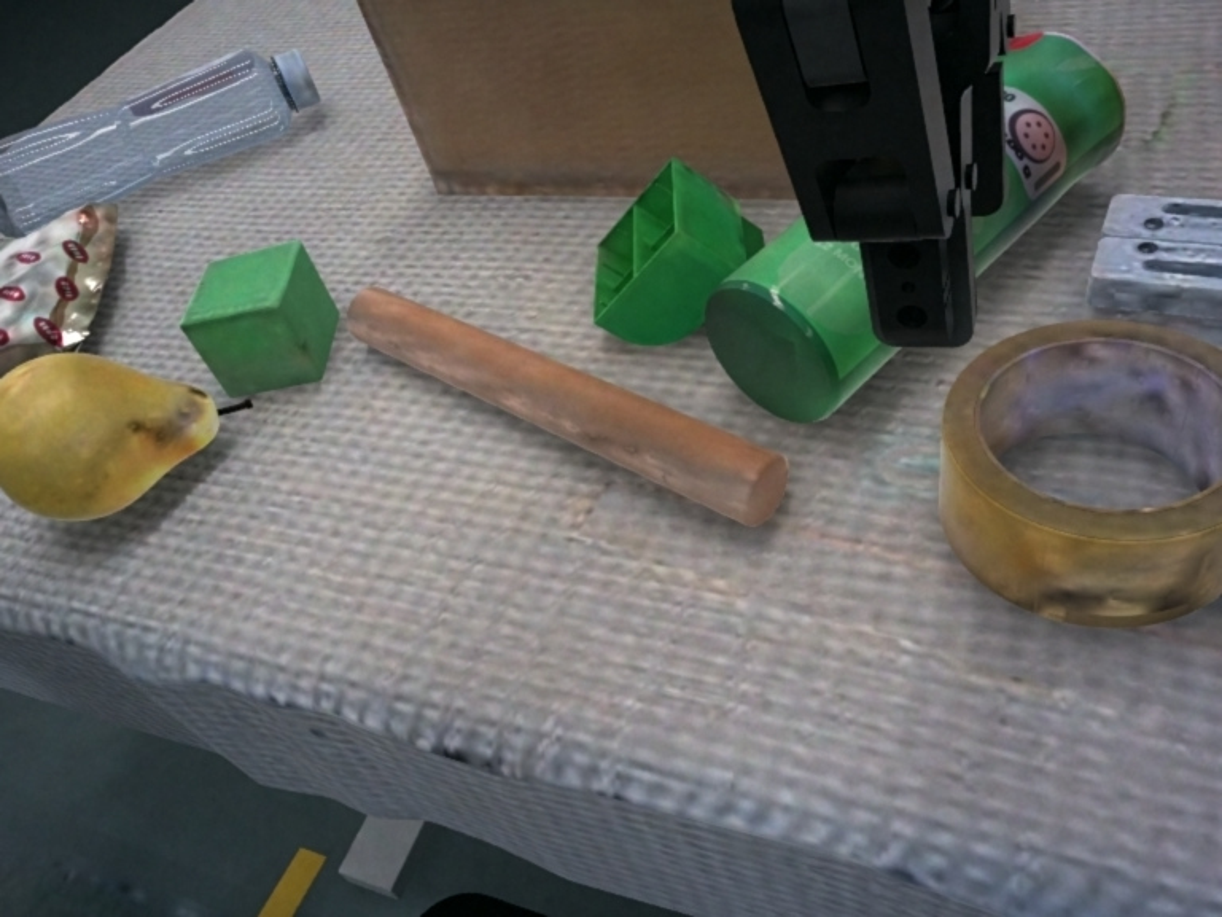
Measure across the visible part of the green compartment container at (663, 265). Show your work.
Physical span ~ 8.6 cm
Edges: (610, 332), (723, 192)
Span in pixels = sqrt((723 - 610)**2 + (332 - 192)**2) = 180 px
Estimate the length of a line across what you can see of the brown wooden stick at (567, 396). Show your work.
Physical span ~ 2.9 cm
Edges: (551, 432), (579, 370)
Span in pixels = sqrt((579 - 551)**2 + (432 - 370)**2) = 68 px
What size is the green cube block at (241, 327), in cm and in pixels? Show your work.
Physical span ~ 7.8 cm
Edges: (189, 341), (333, 303)
Span in pixels = sqrt((333 - 189)**2 + (341 - 303)**2) = 149 px
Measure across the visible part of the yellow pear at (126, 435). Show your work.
Physical span ~ 6.4 cm
Edges: (126, 366), (126, 505)
Span in pixels = 505 - 366 = 139 px
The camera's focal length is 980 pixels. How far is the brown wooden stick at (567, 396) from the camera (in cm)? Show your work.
Depth = focal length * physical span / span in pixels = 980 * 2.9 / 68 = 41.8 cm
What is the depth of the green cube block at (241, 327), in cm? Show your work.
Depth = focal length * physical span / span in pixels = 980 * 7.8 / 149 = 51.3 cm
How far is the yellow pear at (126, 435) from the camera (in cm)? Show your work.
Depth = focal length * physical span / span in pixels = 980 * 6.4 / 139 = 45.1 cm
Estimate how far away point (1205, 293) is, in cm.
38.7
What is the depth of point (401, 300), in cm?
48.1
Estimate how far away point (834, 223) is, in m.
0.179
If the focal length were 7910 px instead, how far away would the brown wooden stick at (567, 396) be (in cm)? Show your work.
Depth = focal length * physical span / span in pixels = 7910 * 2.9 / 68 = 337.3 cm
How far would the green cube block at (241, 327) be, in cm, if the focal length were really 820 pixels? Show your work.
Depth = focal length * physical span / span in pixels = 820 * 7.8 / 149 = 42.9 cm
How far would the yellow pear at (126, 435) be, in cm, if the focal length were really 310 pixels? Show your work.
Depth = focal length * physical span / span in pixels = 310 * 6.4 / 139 = 14.3 cm
